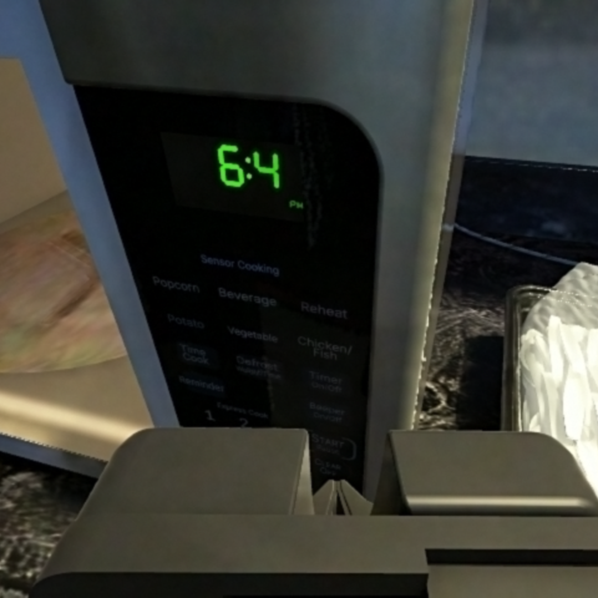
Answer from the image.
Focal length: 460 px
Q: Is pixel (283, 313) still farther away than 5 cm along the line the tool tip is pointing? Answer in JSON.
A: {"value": false}
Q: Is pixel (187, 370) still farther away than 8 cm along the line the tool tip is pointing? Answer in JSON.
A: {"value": false}
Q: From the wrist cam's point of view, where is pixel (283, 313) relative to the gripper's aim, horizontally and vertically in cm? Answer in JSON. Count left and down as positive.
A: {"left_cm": 2, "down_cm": -6}
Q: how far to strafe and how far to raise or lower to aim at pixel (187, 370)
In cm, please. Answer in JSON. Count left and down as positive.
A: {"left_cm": 6, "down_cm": -2}
